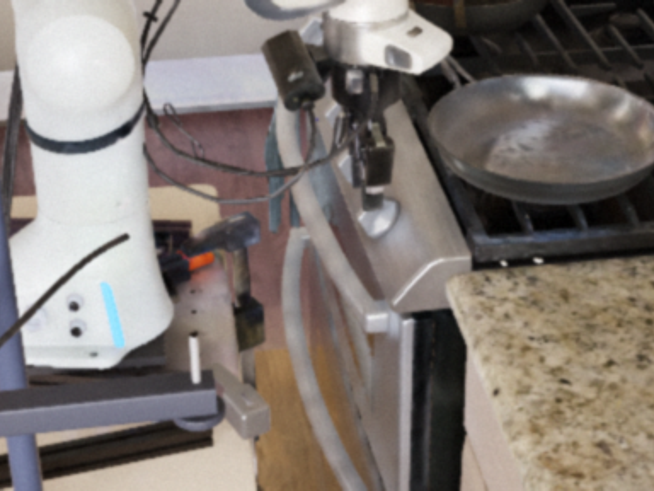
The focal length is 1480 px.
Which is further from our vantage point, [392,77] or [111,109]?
[392,77]

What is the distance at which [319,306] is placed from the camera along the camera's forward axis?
219.7 cm

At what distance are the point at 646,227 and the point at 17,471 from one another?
0.712 meters

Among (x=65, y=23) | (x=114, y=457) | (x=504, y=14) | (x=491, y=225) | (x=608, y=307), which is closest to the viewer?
(x=65, y=23)

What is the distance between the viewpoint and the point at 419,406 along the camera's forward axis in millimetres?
1624

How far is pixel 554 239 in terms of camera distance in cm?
154.7

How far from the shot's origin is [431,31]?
58.75 inches

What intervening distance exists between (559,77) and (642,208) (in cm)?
18.9

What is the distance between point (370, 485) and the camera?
1.817 meters

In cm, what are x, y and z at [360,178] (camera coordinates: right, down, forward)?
(3.7, -7.4, 163.6)

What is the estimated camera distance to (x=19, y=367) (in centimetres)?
118.7

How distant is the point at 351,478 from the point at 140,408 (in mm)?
840

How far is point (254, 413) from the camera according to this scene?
4.579 feet

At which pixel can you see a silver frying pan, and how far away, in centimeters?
(595, 130), 172.9 centimeters

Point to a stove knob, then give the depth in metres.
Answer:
(378, 219), 1.625 metres

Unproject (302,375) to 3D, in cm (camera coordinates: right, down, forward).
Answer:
(-3.3, 17.5, 198.9)

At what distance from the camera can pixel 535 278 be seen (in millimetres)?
1528

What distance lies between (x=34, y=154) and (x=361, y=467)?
2.187 ft

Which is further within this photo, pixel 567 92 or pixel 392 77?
pixel 567 92
